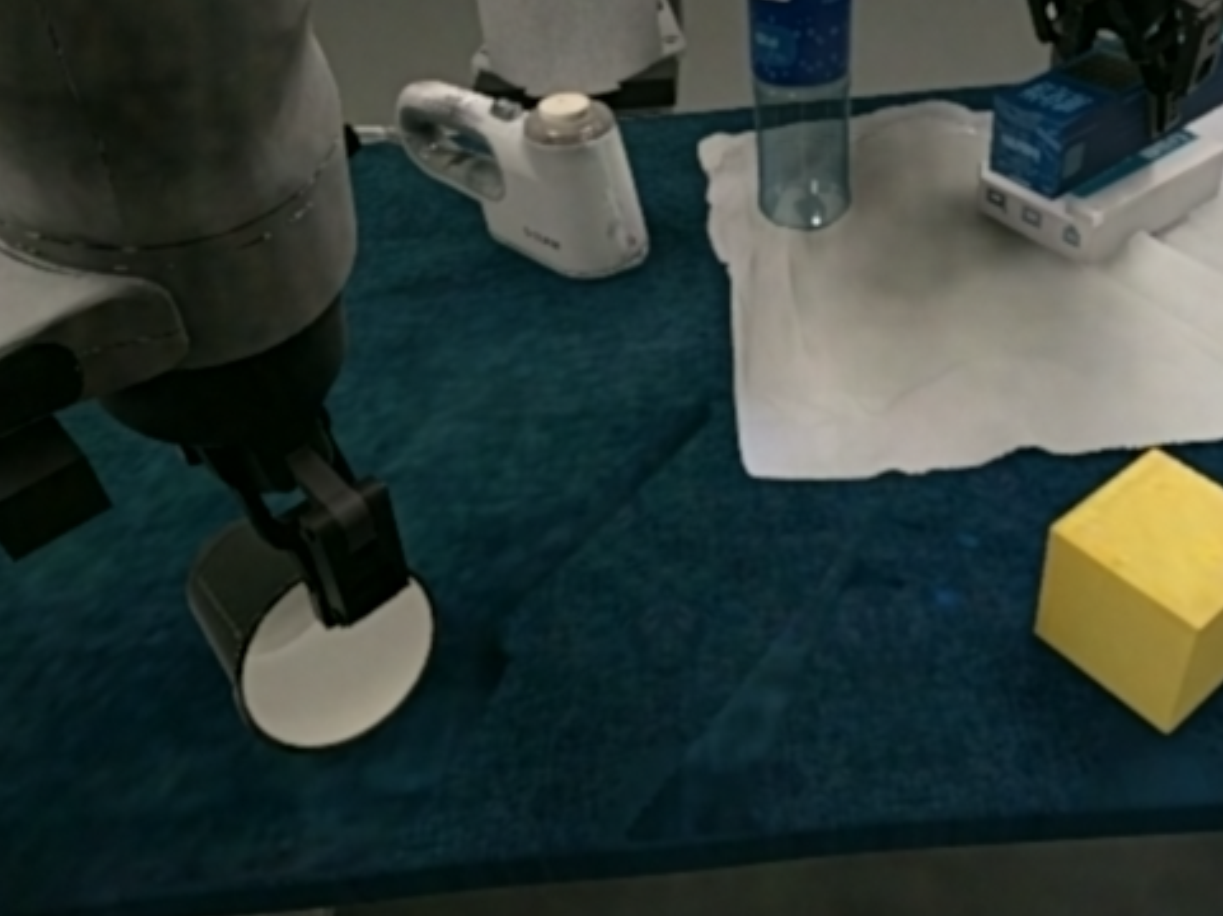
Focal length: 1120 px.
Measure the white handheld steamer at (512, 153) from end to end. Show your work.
Actual size: about 19.4 cm
Endpoints: (399, 97), (642, 219)
Size in the image = sqrt((642 - 399)^2 + (219 - 97)^2) = 272 px
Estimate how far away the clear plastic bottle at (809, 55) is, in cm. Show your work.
Actual size: about 6.2 cm
Endpoints: (750, 55), (851, 55)
Size in the image = 851 - 750 = 101 px
Distance from the camera = focal length * actual size / size in the image = 1120 * 6.2 / 101 = 68.8 cm
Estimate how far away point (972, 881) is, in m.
1.15
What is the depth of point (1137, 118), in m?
0.69
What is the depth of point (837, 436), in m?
0.61
